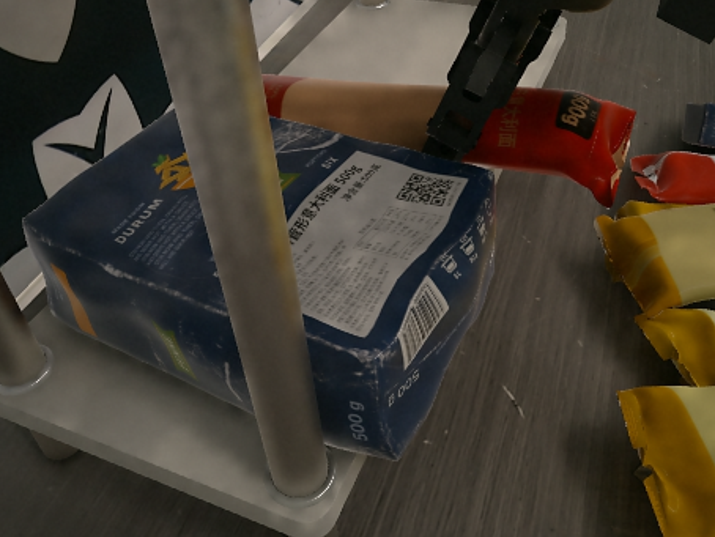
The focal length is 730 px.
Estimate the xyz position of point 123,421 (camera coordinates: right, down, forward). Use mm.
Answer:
(-109, 71, 344)

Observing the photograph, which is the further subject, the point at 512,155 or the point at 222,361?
the point at 512,155

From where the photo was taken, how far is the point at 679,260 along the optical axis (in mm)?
421

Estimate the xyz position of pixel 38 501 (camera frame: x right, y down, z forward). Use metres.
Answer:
(-0.168, 0.122, 0.388)

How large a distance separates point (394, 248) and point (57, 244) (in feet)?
0.507

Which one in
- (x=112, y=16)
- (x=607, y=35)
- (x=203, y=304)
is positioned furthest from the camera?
(x=607, y=35)

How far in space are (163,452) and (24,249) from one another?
27.9 centimetres

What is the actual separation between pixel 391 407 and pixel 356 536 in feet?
0.334

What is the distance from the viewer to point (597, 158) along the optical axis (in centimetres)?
38.1

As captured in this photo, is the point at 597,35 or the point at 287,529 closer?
the point at 287,529

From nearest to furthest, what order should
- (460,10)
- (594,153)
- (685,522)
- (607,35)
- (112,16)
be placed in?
(685,522) < (594,153) < (112,16) < (460,10) < (607,35)

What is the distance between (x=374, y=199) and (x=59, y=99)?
0.317 metres

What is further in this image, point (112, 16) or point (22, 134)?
point (112, 16)

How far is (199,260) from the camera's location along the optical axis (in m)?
0.319

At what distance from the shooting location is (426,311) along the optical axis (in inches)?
11.78

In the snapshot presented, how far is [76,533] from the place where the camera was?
0.374m

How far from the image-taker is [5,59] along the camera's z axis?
49.3 centimetres

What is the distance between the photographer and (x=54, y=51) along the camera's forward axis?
53.1 centimetres

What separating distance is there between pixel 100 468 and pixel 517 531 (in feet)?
0.728

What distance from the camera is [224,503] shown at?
1.055 feet

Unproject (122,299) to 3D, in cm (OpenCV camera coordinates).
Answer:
(-10.5, 1.4, 32.6)

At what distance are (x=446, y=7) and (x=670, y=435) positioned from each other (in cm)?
44.0

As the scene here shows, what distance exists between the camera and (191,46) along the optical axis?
17.0cm
